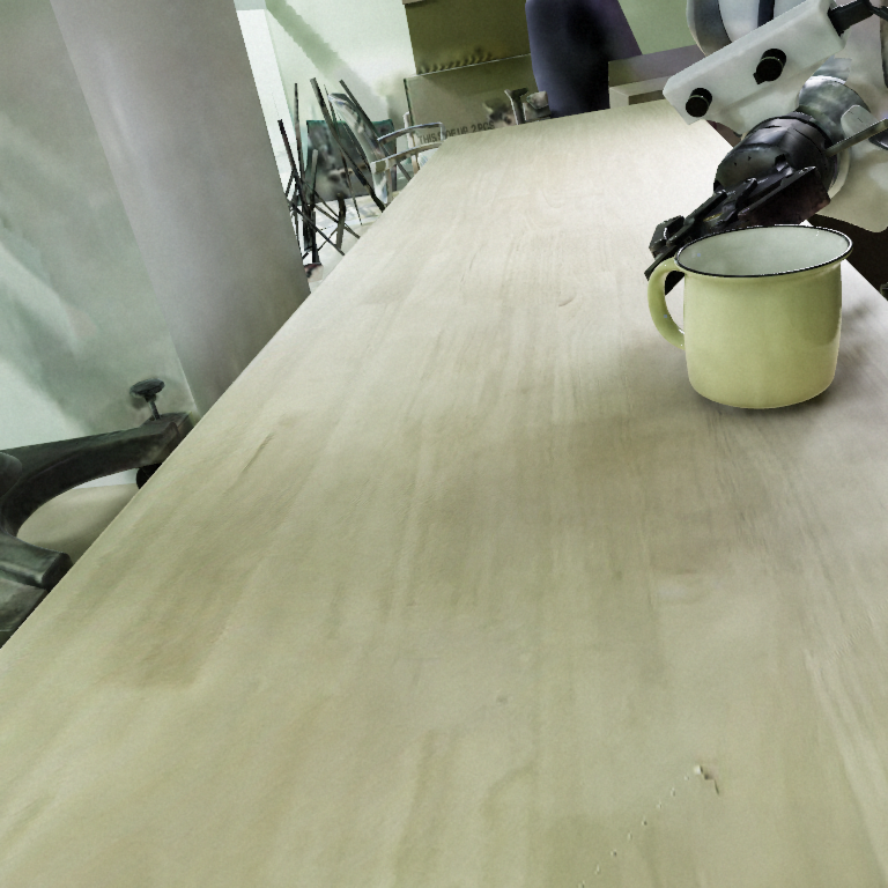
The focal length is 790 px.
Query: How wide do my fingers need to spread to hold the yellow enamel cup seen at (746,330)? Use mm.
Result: 120
